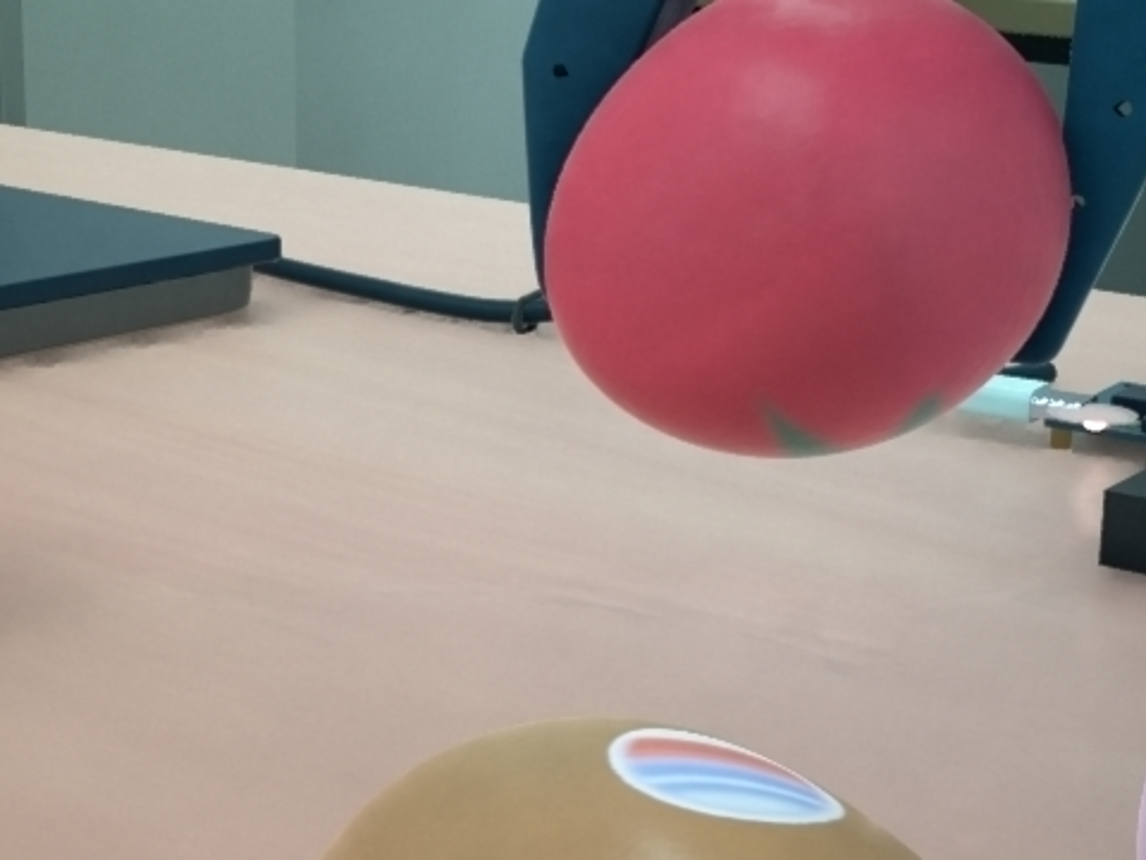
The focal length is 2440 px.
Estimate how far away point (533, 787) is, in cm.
17.8
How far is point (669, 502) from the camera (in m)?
0.449
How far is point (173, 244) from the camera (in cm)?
58.8
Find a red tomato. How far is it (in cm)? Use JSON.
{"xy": [853, 261], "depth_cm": 21.9}
